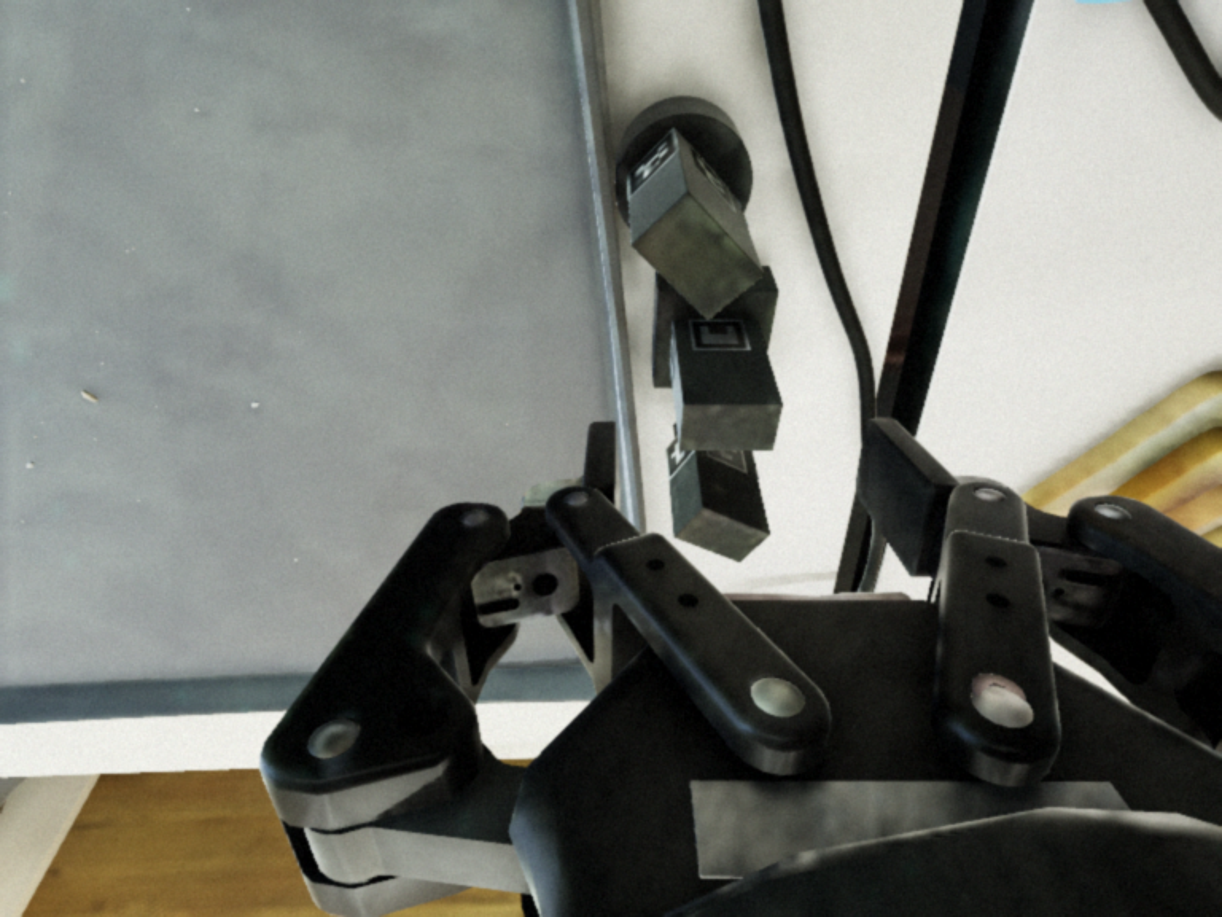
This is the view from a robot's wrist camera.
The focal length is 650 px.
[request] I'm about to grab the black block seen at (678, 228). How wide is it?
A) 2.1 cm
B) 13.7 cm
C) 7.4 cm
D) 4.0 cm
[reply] D
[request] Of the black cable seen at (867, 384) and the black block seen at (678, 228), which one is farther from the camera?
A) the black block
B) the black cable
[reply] B
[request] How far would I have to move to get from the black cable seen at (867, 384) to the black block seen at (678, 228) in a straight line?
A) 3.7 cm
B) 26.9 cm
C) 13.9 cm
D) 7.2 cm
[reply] C
